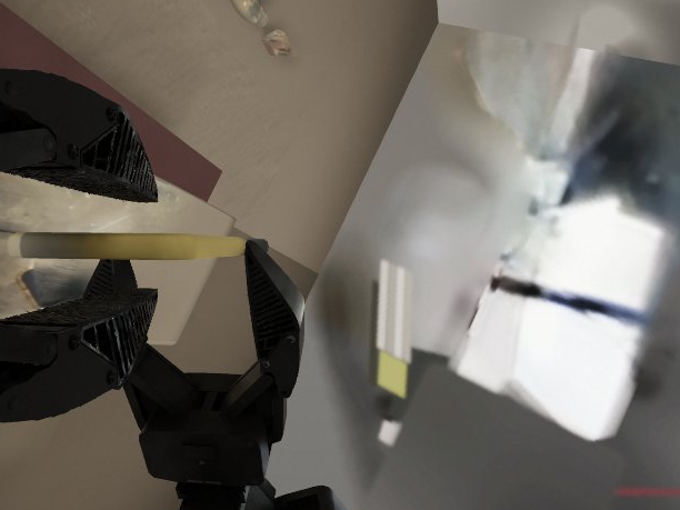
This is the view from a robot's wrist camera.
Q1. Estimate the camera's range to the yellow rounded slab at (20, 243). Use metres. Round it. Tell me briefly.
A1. The range from the camera to the yellow rounded slab at (20, 243) is 0.14m.

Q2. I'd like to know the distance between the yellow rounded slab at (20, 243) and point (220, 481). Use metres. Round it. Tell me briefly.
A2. Measured in 3D, the distance from the yellow rounded slab at (20, 243) to point (220, 481) is 0.20m.

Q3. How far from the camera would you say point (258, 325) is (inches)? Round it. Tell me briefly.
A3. From the viewpoint of this photo, point (258, 325) is 9in away.

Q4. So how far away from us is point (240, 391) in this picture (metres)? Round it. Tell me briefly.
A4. The camera sees point (240, 391) at a depth of 0.27m.

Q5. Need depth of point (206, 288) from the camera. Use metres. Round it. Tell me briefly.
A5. In camera coordinates, point (206, 288) has a depth of 2.01m.

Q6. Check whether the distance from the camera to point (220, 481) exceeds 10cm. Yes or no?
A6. Yes.

